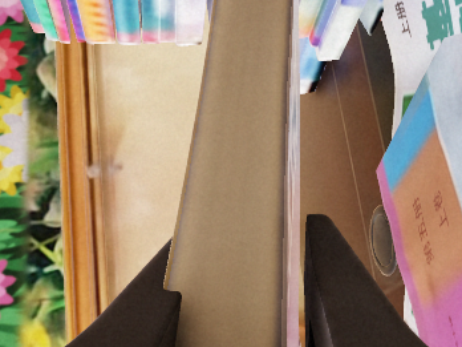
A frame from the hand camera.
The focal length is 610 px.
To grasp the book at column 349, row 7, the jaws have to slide right.
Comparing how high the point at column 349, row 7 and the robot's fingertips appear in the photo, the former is higher.
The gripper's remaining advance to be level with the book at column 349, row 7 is 256 millimeters.
